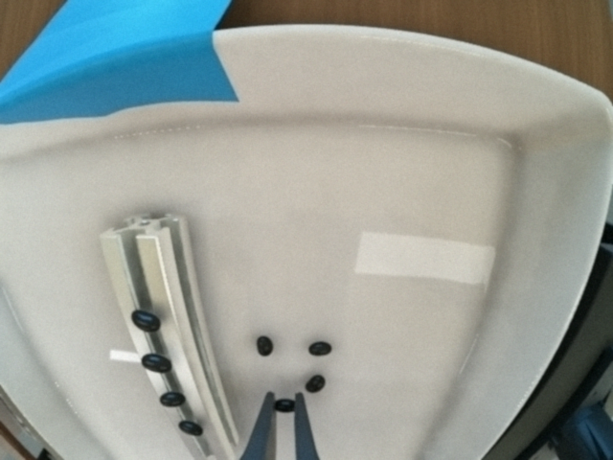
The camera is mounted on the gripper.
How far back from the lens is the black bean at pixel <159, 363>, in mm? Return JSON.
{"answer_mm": 74}

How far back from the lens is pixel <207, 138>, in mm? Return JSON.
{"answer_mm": 76}

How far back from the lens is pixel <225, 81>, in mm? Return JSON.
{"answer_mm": 54}

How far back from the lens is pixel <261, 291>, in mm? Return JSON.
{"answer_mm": 93}

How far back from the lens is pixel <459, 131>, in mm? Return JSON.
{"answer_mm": 74}

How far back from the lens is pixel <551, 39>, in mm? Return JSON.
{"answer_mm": 64}

